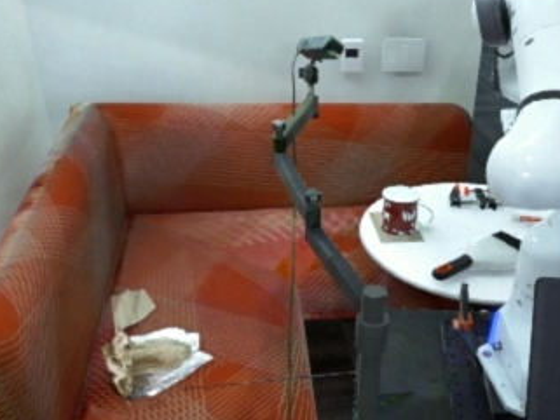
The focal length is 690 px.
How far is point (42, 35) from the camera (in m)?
2.264
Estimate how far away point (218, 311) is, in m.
1.826
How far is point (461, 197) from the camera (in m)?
1.878
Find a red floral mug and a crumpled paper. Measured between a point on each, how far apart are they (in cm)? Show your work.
Red floral mug: at (402, 203), depth ≈ 161.1 cm
Crumpled paper: at (136, 361), depth ≈ 162.3 cm
Offset in the image plane ≈ 72.6 cm
Depth offset = 162.3 − 161.1 = 1.2 cm
Total distance = √(offset in the image plane² + depth offset²) = √(72.6² + 1.2²) = 72.6 cm
